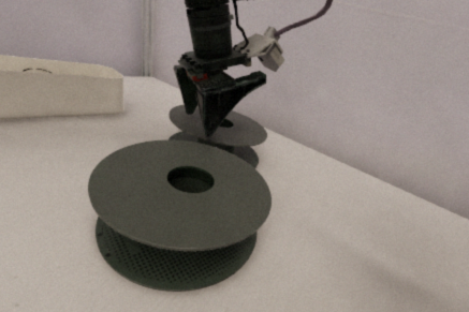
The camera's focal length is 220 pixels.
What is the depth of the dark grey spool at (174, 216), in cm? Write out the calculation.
Real size ≈ 15.8 cm
Opposite edges: (99, 216), (268, 216)
Size in the image = 268 - 99 = 169 px
Depth = focal length · real size / size in the image = 220 · 15.8 / 169 = 20.6 cm
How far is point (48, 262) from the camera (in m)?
0.205
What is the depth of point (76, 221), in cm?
24.8
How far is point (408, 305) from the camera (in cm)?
27.2
